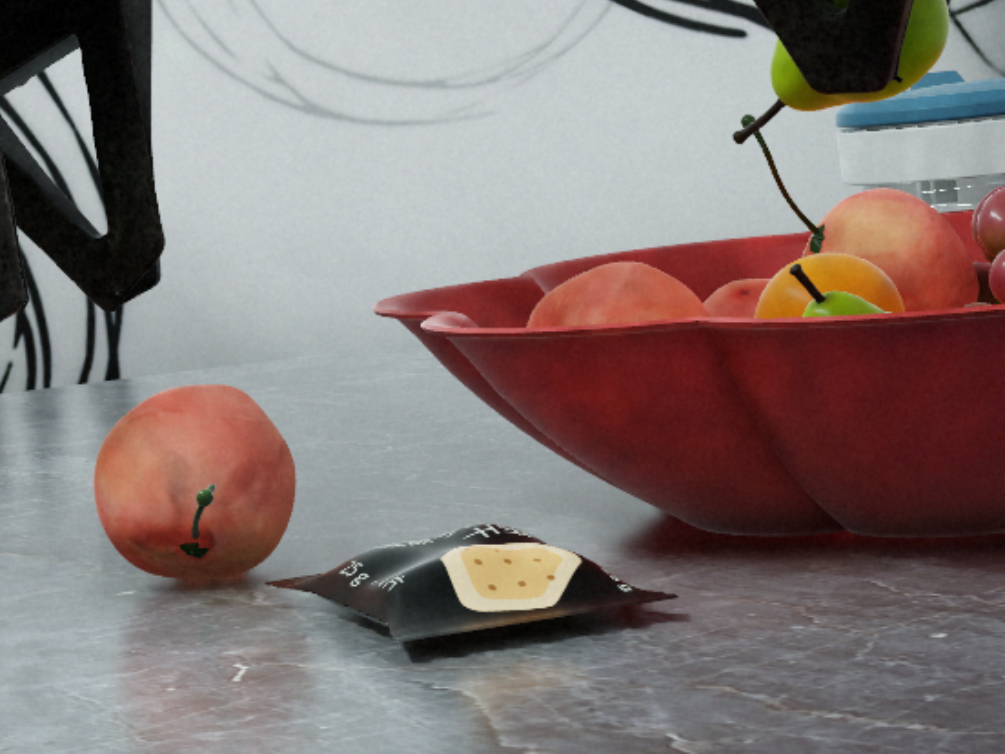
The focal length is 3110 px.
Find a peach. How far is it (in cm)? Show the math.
Pixel: (179, 468)
Edge pixels: (93, 481), (296, 481)
Size in the image = 296 − 93 = 203 px
Real size ≈ 4.3 cm
Depth = focal length × real size / size in the image = 3110 × 4.3 / 203 = 65.9 cm
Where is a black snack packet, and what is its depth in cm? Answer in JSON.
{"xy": [430, 570], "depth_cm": 57.4}
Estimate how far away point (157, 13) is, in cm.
119.9
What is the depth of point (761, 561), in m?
0.615
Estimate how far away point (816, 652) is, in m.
0.523
